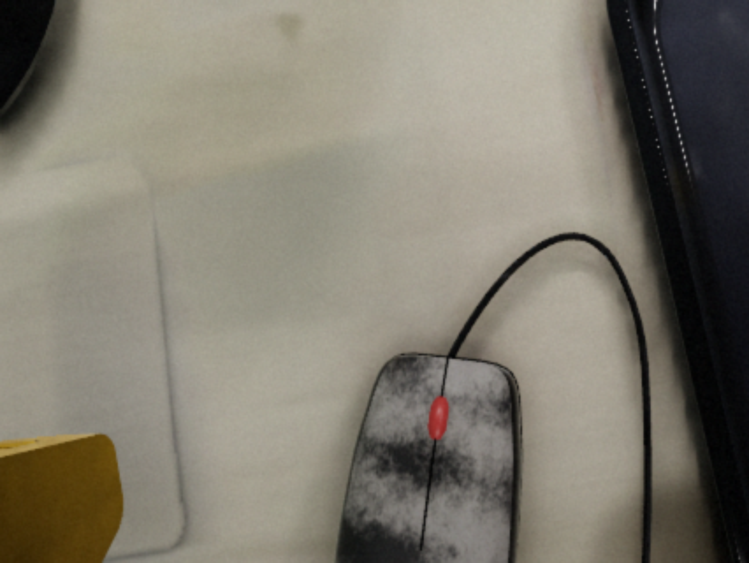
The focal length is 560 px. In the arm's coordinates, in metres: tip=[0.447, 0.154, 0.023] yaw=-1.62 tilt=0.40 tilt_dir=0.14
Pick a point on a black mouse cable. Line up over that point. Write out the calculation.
Black mouse cable: pixel (567, 234)
Going straight down, the gripper lands at: (477, 405)
Error right in the picture ≈ 0.033 m
Error up in the picture ≈ 0.060 m
Picture right, in the arm's axes = (cos(yaw), sin(yaw)) = (cos(-1.62), sin(-1.62)) = (-0.049, -0.999)
Picture up, in the arm's axes = (-sin(yaw), cos(yaw)) = (0.999, -0.049)
Move = error right · picture right + error up · picture up = 0.033 · (-0.049, -0.999) + 0.060 · (0.999, -0.049) = (0.058, -0.036) m
Target = tip + move = (0.447, 0.154) + (0.058, -0.036) = (0.505, 0.118) m
Distance to move = √(0.058² + (-0.036)²) = 0.068 m
Lined up already (within 0.02 m)? 0.068 ≥ 0.02, so no
